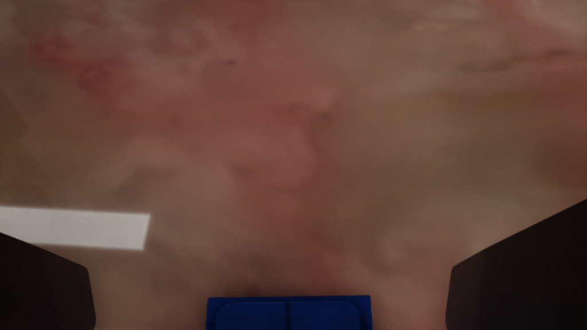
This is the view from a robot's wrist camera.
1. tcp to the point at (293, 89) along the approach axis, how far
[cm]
7.7
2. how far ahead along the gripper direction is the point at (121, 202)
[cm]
4.9
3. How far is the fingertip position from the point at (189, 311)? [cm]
4.1
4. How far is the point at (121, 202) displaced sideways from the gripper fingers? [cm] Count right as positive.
-3.9
